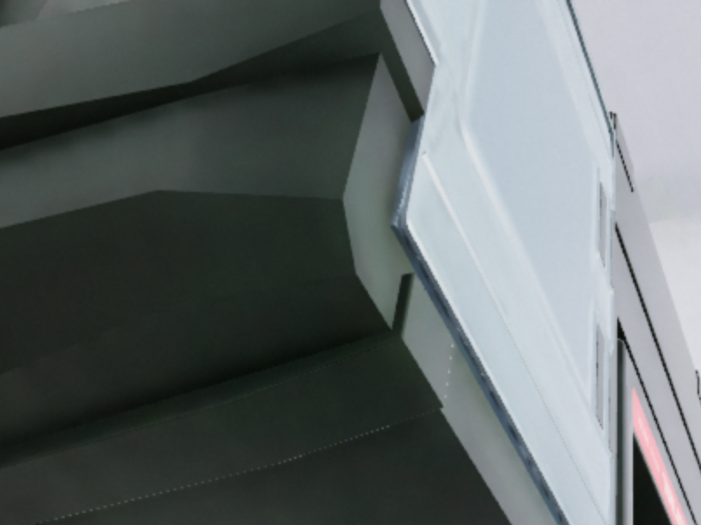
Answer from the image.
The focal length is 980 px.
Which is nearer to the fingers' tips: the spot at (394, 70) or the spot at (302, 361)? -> Looks like the spot at (302, 361).
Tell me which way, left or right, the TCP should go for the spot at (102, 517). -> Easy: left.
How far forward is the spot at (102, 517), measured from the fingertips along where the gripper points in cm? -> 4.4 cm along the approach axis.
